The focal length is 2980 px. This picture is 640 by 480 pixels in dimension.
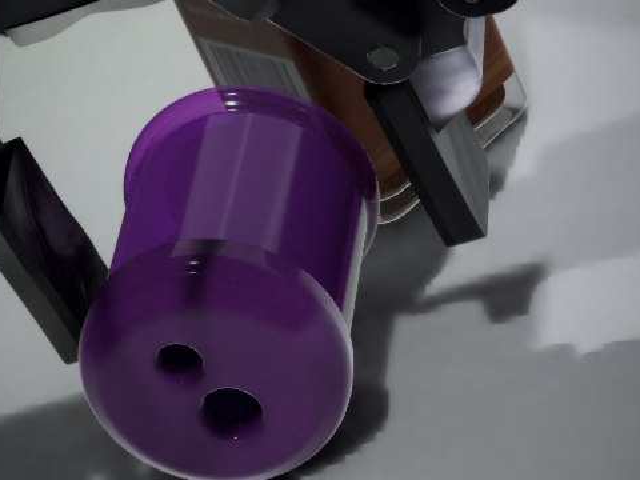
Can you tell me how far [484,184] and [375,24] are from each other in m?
0.050

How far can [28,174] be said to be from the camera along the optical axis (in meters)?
0.517

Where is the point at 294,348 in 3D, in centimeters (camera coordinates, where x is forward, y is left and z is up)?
(48.5, 0.4, -1.8)

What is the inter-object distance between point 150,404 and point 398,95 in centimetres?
6.7

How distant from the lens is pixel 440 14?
1.546 ft

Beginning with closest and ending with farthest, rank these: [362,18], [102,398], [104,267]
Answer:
[362,18] → [102,398] → [104,267]

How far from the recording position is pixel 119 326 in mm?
487

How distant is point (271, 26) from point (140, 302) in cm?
7.5

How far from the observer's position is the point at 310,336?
48.6cm

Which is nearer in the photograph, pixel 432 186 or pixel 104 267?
pixel 432 186

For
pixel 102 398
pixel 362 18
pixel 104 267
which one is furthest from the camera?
pixel 104 267

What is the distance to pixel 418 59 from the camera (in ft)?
1.545

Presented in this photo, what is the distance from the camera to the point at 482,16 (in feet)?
1.524

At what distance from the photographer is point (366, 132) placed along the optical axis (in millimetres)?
546

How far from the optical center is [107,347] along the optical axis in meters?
0.490

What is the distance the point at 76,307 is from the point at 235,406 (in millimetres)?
38

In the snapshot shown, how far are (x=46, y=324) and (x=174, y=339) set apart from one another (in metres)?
0.039

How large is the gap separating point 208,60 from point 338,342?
94 mm

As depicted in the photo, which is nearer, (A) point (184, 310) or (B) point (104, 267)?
(A) point (184, 310)

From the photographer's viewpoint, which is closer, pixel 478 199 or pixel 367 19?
pixel 367 19

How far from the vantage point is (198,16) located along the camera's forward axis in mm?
557

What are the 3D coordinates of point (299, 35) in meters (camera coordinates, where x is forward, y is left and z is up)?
(0.469, 0.003, 0.032)

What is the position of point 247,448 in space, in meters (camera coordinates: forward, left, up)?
(0.498, 0.012, -0.035)
